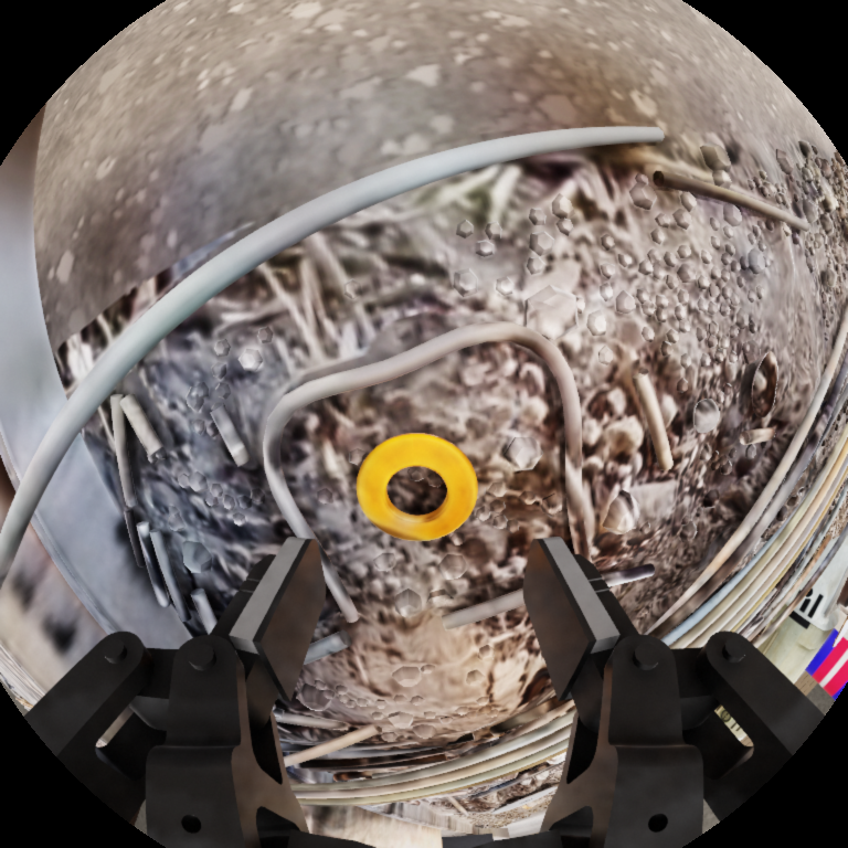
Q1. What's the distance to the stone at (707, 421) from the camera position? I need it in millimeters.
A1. The stone at (707, 421) sits about 106 mm away.

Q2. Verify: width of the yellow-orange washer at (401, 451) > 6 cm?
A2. no

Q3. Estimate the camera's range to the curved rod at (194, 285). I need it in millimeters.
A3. That's 49 mm.

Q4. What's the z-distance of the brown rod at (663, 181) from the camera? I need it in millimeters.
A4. It's roughly 82 mm from the lens.

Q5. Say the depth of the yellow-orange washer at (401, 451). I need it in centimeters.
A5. It's 10.6 cm away.

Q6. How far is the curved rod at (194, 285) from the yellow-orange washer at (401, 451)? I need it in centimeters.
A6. ~7.5 cm

